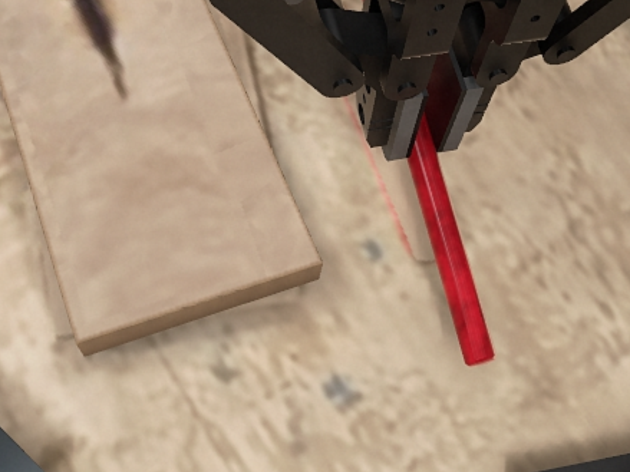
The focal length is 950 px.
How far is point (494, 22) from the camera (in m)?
0.235
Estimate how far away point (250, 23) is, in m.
0.206
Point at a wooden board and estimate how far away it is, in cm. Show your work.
Location: (89, 19)
Edges: (1, 92), (214, 22)
Size in the image = √((214 − 1)² + (92 − 22)²) = 224 px
True size ≈ 7.0 cm
Depth = focal length × true size ÷ size in the image = 950 × 7.0 ÷ 224 = 29.7 cm
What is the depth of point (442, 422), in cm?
30.0
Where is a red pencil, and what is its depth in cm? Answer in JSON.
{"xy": [475, 332], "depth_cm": 26.9}
